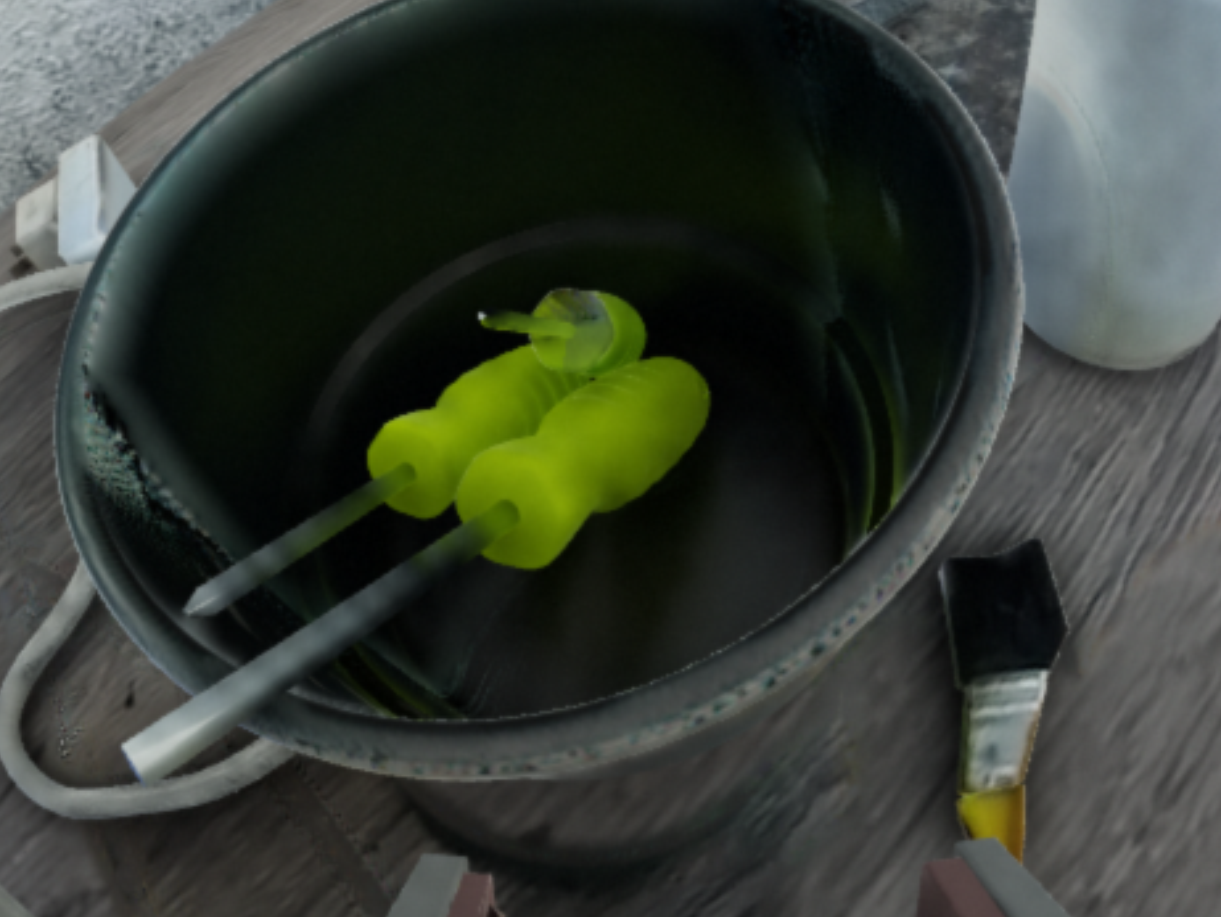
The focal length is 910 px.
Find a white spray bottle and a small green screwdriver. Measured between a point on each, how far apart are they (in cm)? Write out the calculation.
White spray bottle: at (1121, 120), depth ≈ 18.1 cm
Small green screwdriver: at (569, 329), depth ≈ 18.0 cm
Offset across the image ≈ 13.2 cm
Depth offset = 18.1 - 18.0 = 0.1 cm
Distance = √(offset across the image² + depth offset²) = √(13.2² + 0.1²) = 13.2 cm
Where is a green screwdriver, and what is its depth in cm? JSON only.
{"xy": [519, 487], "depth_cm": 15.9}
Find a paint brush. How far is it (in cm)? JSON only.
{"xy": [1002, 590], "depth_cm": 21.1}
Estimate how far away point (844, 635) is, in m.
0.100
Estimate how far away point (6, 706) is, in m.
0.226
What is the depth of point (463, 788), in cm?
21.1
